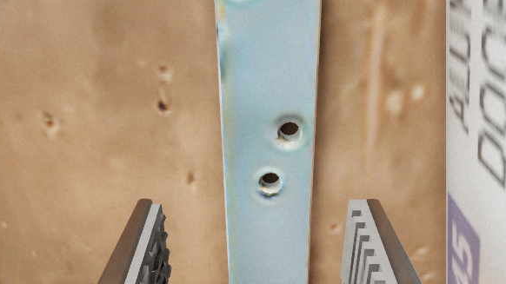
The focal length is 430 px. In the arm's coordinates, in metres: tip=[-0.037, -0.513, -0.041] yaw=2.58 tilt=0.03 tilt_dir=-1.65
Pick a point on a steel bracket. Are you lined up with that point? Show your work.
Steel bracket: at (283, 60)
Where the gripper would land: (259, 187)
Error right in the picture ≈ 0.006 m
Error up in the picture ≈ 0.039 m
Picture right, in the arm's axes = (cos(yaw), sin(yaw)) = (cos(2.58), sin(2.58)) = (-0.846, 0.533)
Picture up, in the arm's axes = (-sin(yaw), cos(yaw)) = (-0.533, -0.846)
Move = error right · picture right + error up · picture up = 0.006 · (-0.846, 0.533) + 0.039 · (-0.533, -0.846) = (-0.026, -0.030) m
Goal = tip + move = (-0.037, -0.513) + (-0.026, -0.030) = (-0.063, -0.543) m
Distance to move = √((-0.026)² + (-0.030)²) = 0.040 m
Lined up (within 0.02 m)? 0.040 ≥ 0.02, so no
